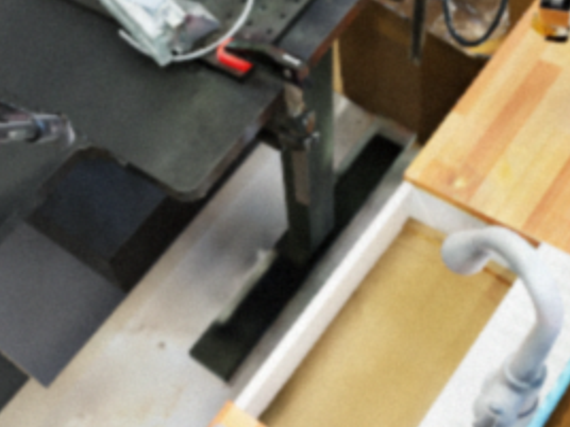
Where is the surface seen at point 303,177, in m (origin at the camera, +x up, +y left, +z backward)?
(0.042, -0.020, -0.878)

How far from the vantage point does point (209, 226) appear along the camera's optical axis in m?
1.497

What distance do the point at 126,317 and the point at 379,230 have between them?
2.383ft

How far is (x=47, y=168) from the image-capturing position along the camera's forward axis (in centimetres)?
72.9

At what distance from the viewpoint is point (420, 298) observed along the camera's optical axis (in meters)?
0.872

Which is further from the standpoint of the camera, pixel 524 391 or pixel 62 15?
pixel 62 15

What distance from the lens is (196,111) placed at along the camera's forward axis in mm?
749

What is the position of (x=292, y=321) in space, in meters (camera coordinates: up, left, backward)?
(-0.205, -0.012, -1.378)

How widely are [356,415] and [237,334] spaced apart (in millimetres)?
547

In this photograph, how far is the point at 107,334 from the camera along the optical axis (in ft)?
4.531

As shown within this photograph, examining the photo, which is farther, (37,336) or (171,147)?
(37,336)

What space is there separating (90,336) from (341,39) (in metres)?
0.761

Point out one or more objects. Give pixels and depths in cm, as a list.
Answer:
- gray faucet [468, 245]: 60.8 cm

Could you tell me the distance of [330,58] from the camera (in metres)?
1.031

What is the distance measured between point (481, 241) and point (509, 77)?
1.273 feet

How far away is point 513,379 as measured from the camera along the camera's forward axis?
25.46 inches

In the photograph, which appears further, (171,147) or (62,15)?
(62,15)

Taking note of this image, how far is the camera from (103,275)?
142.1 cm
